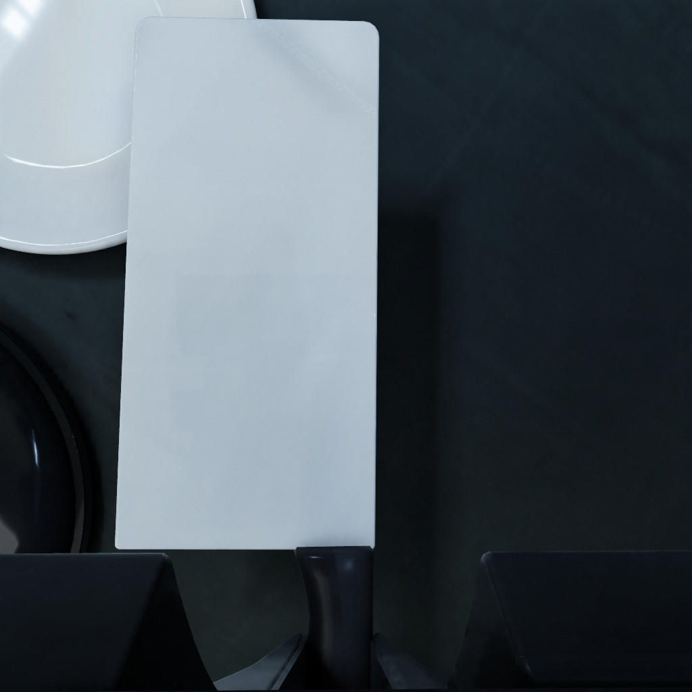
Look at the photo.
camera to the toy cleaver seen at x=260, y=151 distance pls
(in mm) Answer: 136 mm.
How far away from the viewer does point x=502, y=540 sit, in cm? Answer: 19.6 cm.
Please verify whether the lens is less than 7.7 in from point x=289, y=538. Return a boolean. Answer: True
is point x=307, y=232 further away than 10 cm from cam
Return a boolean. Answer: True
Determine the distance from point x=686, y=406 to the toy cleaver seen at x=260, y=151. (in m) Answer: 0.135 m.
